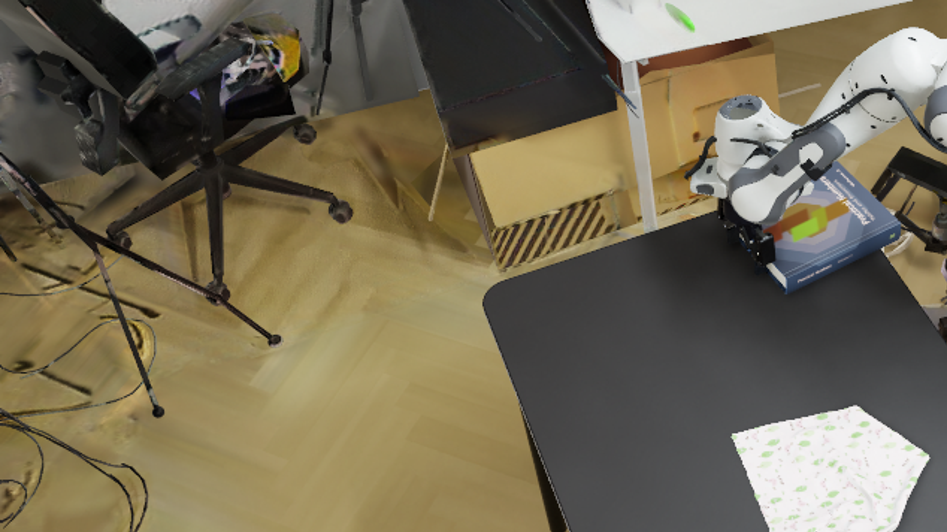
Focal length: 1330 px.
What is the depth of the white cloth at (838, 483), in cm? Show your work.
Actual size ~ 25.8 cm
Opposite edges: (758, 500), (924, 465)
Size in the image = sqrt((924 - 758)**2 + (500 - 465)**2) = 170 px
Depth = focal length * actual size / size in the image = 1330 * 25.8 / 170 = 201.8 cm
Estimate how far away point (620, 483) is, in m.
2.096
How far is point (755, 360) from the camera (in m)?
2.221
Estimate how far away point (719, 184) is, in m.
2.201
